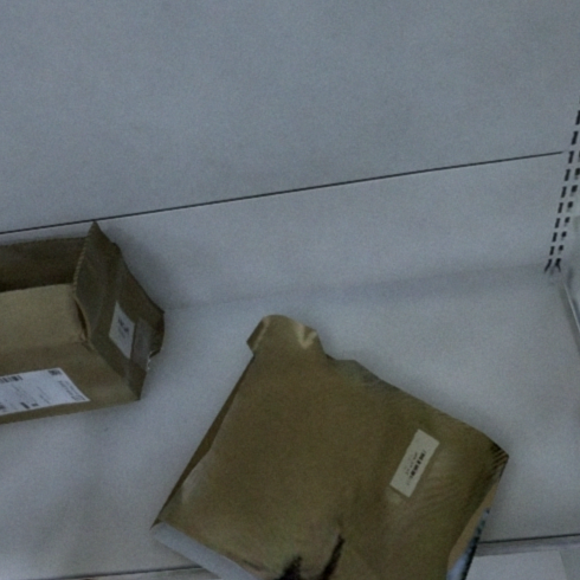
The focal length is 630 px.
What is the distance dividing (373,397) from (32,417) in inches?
15.05

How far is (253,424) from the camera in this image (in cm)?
65.9

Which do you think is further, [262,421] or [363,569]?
[262,421]

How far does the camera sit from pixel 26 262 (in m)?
0.686

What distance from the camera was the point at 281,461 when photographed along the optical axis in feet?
2.068

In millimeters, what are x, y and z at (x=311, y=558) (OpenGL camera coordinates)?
(21, -232, -571)

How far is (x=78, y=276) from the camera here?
0.586 m

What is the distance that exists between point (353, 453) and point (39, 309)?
0.329m

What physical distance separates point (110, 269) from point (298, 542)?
0.322 metres

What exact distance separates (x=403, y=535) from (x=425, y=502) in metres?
0.035

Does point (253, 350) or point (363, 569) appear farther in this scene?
point (253, 350)

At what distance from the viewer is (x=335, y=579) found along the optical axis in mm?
560

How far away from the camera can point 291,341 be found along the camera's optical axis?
27.61 inches

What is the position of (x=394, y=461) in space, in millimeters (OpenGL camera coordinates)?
(101, -161, -607)

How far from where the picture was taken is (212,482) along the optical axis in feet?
2.057

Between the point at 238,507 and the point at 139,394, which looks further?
the point at 139,394

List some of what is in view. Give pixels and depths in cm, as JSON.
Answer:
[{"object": "flat brown package", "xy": [326, 485], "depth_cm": 60.5}, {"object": "brown cardboard box", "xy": [36, 333], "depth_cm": 62.2}]

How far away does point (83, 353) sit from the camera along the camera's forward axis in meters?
0.632
